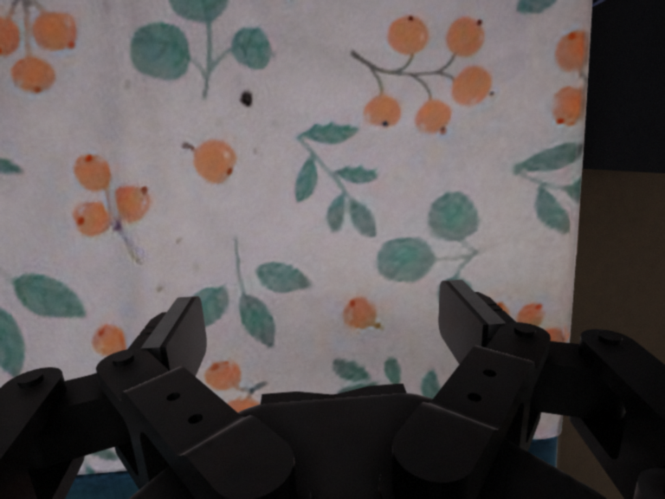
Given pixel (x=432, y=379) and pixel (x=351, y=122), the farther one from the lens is pixel (x=432, y=379).
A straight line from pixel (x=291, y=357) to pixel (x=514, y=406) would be 21.0 cm long.
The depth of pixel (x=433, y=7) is 22.9 cm.
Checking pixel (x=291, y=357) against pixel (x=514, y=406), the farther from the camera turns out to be pixel (x=291, y=357).
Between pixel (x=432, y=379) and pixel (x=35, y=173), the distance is 27.6 cm.
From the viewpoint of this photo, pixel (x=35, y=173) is 23.7 cm away.
